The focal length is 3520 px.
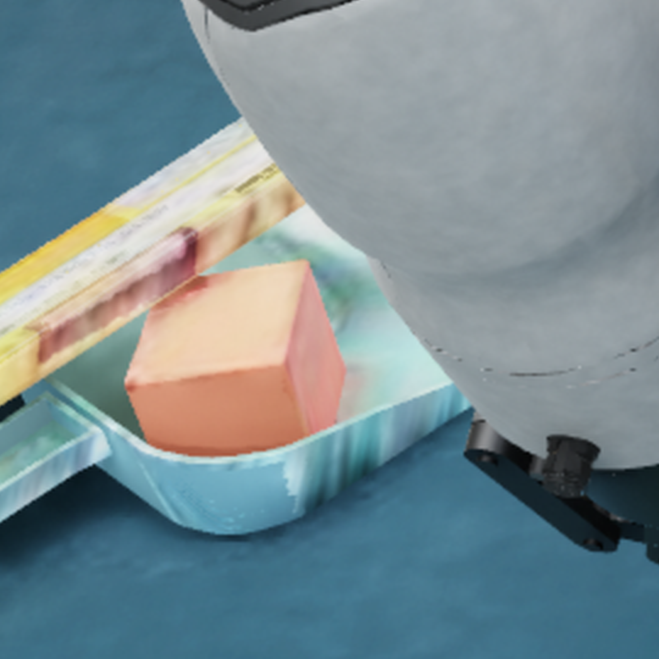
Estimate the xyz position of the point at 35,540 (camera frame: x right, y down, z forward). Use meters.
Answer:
(-0.090, 0.064, 1.074)

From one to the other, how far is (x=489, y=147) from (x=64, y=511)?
1.559 ft

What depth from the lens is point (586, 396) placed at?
70.3 centimetres

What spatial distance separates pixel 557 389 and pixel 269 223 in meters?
0.38

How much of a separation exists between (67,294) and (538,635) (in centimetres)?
18.8

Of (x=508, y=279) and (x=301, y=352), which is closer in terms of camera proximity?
(x=508, y=279)

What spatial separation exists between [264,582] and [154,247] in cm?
11.0

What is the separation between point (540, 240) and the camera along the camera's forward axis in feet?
2.14

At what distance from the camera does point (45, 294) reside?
1.08 m

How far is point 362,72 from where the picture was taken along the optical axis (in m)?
0.61

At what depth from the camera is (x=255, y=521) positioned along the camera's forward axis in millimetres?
1045

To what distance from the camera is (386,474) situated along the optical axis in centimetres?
105.3

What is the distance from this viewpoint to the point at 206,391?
3.412 ft

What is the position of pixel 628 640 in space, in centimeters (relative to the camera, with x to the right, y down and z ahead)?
(8.2, 8.5, 97.3)

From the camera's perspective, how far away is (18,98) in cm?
126.7

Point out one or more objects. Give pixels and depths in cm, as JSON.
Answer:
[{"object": "yellow box", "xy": [28, 325], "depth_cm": 106.2}]

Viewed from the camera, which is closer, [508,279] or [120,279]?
[508,279]

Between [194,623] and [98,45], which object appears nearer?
[194,623]
